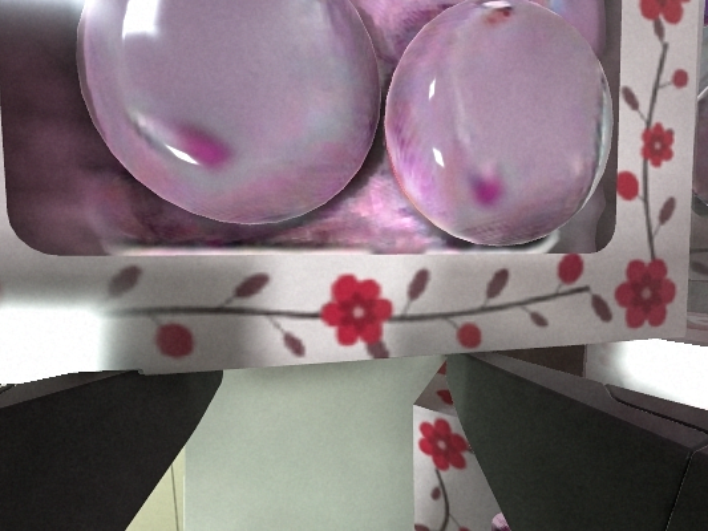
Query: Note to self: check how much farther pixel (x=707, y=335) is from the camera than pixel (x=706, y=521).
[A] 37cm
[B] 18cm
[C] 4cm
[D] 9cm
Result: [D] 9cm
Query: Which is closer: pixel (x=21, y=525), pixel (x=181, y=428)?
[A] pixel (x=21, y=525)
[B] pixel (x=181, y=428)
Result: [A] pixel (x=21, y=525)
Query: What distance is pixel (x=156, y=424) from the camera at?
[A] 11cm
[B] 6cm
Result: [B] 6cm
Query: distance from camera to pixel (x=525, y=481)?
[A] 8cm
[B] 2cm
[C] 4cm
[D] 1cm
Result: [C] 4cm
